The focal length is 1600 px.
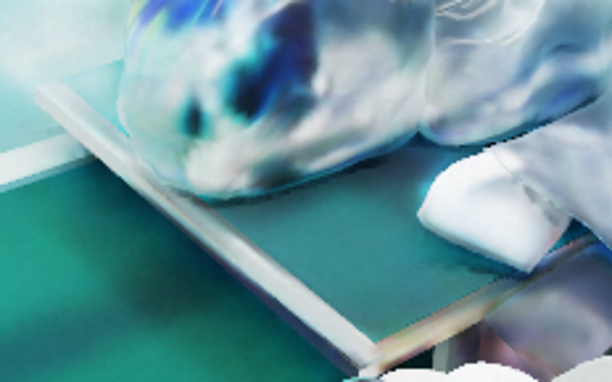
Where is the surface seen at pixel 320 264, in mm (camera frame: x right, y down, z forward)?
(9, 47, 1022)

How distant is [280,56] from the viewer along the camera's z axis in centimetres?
105.3

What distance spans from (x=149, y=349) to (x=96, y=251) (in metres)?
0.13

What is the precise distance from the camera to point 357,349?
0.94 m

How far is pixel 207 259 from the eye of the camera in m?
1.15

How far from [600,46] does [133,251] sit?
1.208 ft

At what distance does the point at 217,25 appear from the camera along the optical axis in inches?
41.34

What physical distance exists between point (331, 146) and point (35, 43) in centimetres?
44.0

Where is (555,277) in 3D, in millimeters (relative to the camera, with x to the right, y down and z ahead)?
(155, 54, 995)

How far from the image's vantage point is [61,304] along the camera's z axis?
42.96 inches

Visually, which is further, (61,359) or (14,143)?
(14,143)

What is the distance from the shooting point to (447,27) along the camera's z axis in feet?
3.71

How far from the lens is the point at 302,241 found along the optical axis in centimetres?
104.5

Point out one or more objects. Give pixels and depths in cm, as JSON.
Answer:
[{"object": "small white packaging", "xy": [520, 233], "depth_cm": 102.2}, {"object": "crumpled plastic bag", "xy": [344, 85], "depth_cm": 107.3}, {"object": "long thin bar", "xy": [204, 225], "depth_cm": 105.9}]

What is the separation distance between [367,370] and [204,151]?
207 mm

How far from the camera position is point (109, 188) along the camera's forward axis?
1228 millimetres
